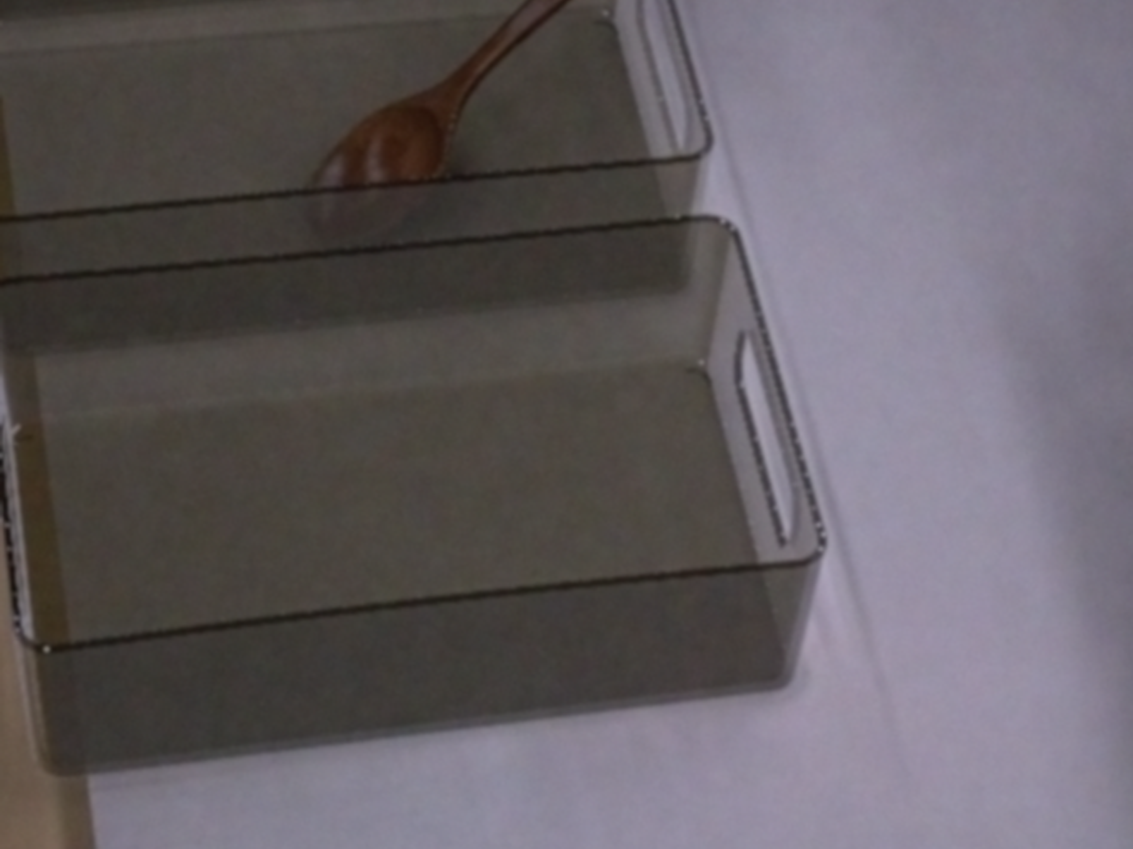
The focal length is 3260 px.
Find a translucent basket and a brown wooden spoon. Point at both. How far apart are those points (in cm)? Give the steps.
Translucent basket: pixel (343, 501), depth ≈ 113.6 cm
Brown wooden spoon: pixel (374, 156), depth ≈ 122.1 cm
Gap across the image ≈ 13.0 cm
Depth gap = 122.1 - 113.6 = 8.5 cm
Straight-line distance = √(gap across the image² + depth gap²) = √(13.0² + 8.5²) = 15.5 cm
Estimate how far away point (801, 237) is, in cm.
123.8
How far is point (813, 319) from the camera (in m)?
1.215
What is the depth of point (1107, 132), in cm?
129.1
